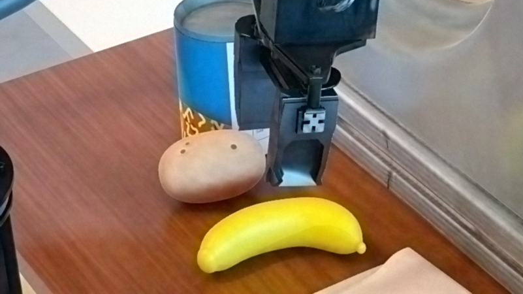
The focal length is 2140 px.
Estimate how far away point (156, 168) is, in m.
1.24
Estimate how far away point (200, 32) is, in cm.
122.7
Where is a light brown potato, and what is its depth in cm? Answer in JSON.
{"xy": [230, 170], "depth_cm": 118.4}
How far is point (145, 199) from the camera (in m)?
1.21
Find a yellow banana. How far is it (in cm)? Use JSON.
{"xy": [288, 230], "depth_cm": 114.3}
